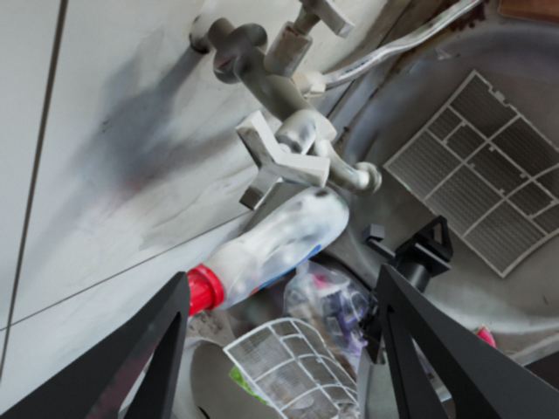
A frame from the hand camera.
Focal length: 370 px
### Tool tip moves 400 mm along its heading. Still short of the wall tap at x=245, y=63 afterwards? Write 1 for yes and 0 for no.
0

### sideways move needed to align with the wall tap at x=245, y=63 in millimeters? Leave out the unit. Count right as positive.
-25

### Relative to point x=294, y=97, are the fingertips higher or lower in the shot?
lower

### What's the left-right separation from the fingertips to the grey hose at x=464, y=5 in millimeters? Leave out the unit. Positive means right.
+195

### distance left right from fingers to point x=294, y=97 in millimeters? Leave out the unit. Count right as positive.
+9

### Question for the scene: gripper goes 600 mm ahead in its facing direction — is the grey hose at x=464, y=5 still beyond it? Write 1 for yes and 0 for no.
0

